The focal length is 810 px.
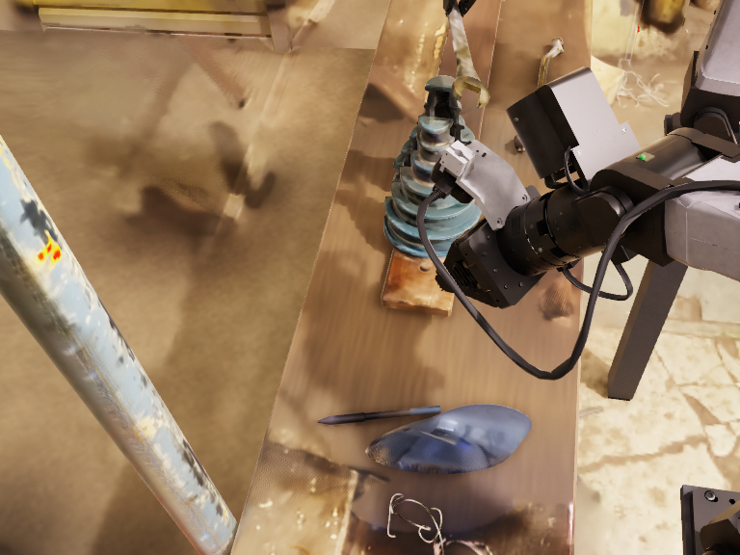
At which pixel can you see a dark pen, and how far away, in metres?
(350,416), 0.824 metres

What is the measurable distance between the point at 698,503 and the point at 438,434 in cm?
24.5

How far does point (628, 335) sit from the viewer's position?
1.268m

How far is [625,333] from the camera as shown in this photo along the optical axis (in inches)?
51.04

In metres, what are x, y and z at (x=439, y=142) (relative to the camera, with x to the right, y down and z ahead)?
(0.073, -0.141, 0.847)

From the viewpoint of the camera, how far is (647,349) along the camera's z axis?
1279 mm

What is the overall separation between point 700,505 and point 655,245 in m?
0.346

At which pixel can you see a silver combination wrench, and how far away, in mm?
(471, 82), 798 mm

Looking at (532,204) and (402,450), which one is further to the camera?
(402,450)

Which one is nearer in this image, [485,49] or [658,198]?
[658,198]

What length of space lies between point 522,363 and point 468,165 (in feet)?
0.556

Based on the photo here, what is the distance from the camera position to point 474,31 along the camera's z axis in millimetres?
1188

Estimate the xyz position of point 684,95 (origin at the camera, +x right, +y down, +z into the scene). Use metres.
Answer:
(0.350, -0.202, 0.907)

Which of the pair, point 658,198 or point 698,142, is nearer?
point 658,198

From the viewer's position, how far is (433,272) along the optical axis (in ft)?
3.027

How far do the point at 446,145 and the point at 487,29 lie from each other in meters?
0.417

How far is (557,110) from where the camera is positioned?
565mm

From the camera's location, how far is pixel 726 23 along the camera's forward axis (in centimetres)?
81.5

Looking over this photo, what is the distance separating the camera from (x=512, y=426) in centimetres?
80.8
